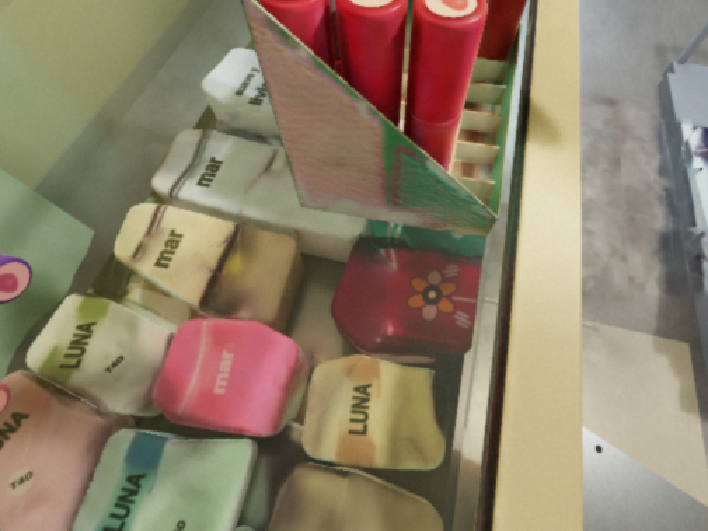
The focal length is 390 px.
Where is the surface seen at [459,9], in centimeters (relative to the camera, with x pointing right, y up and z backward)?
(2.3, 5.7, -7.7)

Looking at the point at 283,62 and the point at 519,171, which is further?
the point at 519,171

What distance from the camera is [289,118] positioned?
11.2 centimetres

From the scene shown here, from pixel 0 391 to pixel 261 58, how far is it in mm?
131

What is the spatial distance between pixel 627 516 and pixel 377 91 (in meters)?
0.661

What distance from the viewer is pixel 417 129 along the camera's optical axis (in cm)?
10.7

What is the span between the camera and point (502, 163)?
0.468 feet

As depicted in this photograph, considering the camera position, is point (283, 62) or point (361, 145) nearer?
point (283, 62)

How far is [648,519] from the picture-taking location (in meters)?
0.522

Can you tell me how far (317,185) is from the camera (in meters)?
0.143

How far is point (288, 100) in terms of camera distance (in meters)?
0.105

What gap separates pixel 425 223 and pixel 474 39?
78 millimetres

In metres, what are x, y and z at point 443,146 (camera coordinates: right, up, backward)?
(0.028, 0.038, -0.112)

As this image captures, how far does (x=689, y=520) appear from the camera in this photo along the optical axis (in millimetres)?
517

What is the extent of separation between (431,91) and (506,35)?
0.357 feet

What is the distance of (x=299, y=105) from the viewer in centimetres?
10.6
